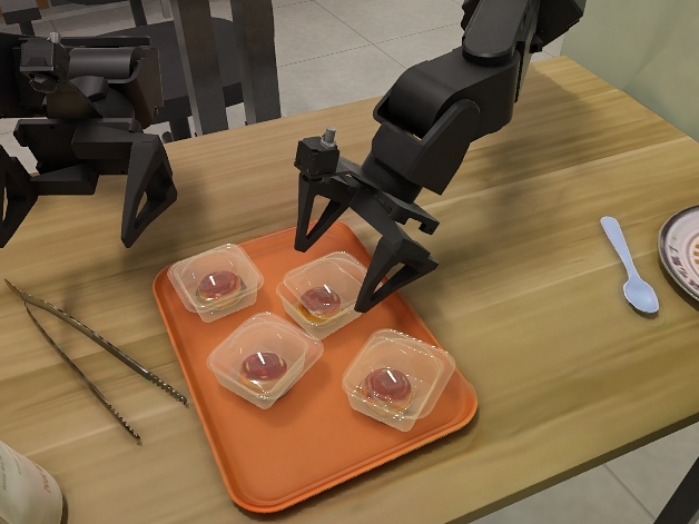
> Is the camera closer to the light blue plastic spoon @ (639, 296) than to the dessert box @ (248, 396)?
no
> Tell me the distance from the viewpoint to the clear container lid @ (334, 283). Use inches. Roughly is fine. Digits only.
23
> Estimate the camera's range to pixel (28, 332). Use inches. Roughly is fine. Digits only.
24
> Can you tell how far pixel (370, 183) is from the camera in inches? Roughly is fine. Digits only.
21
